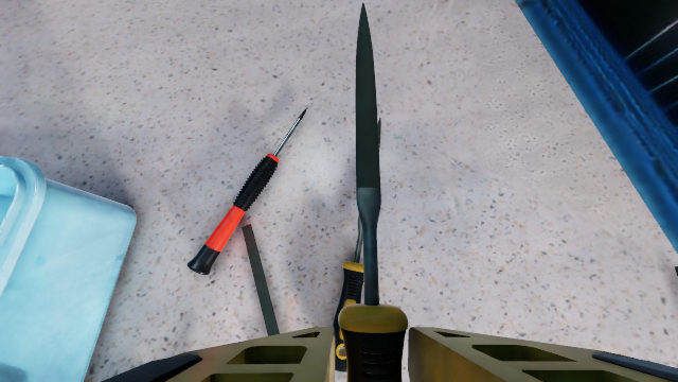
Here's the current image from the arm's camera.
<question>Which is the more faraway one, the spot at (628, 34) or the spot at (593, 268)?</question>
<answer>That would be the spot at (628, 34).</answer>
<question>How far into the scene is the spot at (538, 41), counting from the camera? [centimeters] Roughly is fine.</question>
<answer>Looks like 22 cm.</answer>
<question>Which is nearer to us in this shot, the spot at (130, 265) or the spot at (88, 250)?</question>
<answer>The spot at (88, 250) is nearer the lens.</answer>
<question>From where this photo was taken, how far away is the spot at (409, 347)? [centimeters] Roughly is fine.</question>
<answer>Looks like 6 cm.</answer>
